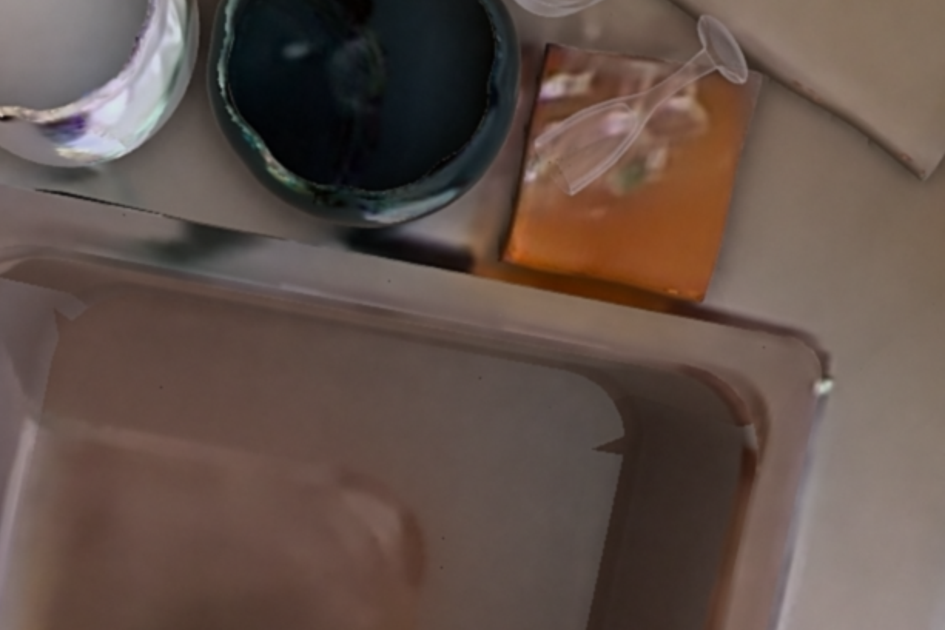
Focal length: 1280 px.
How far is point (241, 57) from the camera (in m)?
0.488
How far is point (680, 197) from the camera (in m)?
0.521
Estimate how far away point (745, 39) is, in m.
0.519
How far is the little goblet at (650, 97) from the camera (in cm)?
49.4
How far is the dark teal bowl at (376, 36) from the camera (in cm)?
45.7
